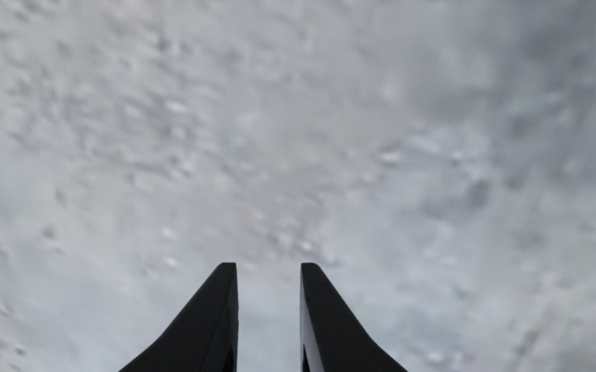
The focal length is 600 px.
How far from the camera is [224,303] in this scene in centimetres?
9.1

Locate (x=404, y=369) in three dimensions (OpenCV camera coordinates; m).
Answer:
(0.013, 0.022, 0.071)

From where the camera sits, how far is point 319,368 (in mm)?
76

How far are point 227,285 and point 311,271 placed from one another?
0.016 metres

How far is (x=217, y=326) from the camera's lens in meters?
0.083

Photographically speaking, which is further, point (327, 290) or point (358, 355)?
point (327, 290)

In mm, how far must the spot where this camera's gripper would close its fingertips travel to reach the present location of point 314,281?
18

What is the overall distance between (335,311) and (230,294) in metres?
0.019

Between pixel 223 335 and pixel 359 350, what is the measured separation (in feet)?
0.077

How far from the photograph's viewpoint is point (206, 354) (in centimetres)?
7.5

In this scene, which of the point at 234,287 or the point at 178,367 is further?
the point at 234,287

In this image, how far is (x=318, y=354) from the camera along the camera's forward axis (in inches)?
3.01

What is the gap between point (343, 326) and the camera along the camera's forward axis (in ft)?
0.271

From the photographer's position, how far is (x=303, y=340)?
0.102 metres

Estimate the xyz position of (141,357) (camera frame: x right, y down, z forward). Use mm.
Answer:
(-19, 21, 73)

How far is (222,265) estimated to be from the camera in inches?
4.24

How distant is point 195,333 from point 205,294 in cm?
1.4

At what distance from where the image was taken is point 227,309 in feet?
0.306

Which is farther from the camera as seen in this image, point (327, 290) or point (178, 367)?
point (327, 290)

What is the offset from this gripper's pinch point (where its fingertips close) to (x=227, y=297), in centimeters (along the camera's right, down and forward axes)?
(-0.5, -0.2, -2.2)

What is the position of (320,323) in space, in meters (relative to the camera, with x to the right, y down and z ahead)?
(0.003, 0.019, 0.084)
